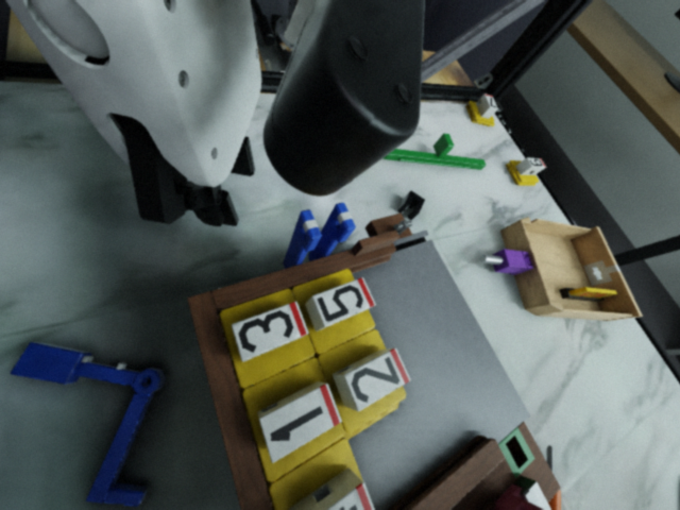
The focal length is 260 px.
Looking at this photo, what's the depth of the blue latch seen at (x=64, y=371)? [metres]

0.178m

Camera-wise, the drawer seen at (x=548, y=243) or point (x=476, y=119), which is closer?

The drawer seen at (x=548, y=243)

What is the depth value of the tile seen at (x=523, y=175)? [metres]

0.482m

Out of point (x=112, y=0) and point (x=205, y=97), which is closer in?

Point (x=112, y=0)

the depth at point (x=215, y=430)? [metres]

0.206m

